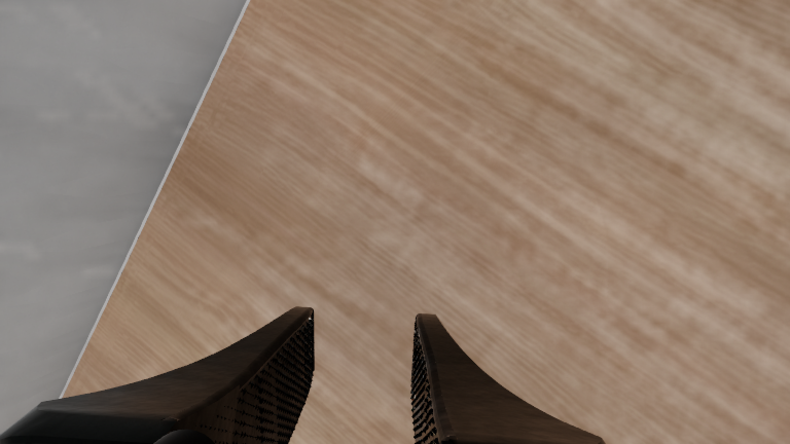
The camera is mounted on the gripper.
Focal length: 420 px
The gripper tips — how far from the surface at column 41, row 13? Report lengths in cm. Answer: 19.4 cm.
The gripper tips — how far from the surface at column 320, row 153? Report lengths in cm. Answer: 15.2 cm.
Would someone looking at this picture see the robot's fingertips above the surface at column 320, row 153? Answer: No.
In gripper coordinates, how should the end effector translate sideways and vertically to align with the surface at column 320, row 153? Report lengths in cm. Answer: Left: 4.2 cm, up: 3.9 cm.
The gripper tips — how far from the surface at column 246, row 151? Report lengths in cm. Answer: 18.5 cm.
